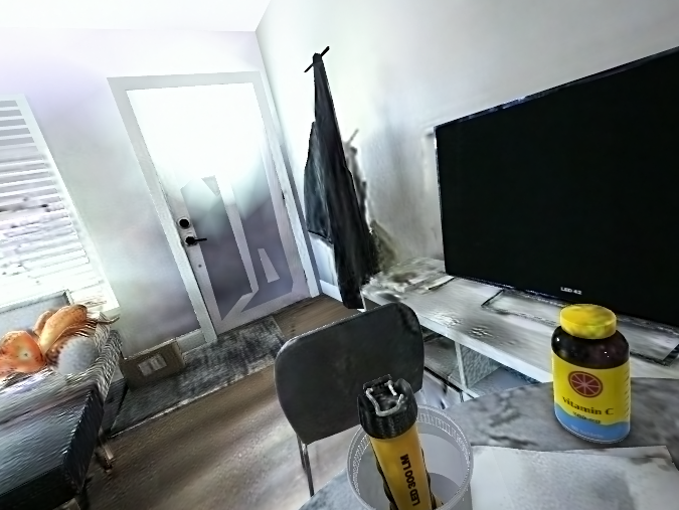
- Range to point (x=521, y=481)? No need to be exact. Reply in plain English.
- The depth is 36 cm.
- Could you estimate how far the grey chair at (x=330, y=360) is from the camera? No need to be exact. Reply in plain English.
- The grey chair at (x=330, y=360) sits about 78 cm away.
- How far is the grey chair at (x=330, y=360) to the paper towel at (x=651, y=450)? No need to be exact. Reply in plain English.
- Around 58 cm.
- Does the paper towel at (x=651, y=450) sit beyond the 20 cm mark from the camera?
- yes
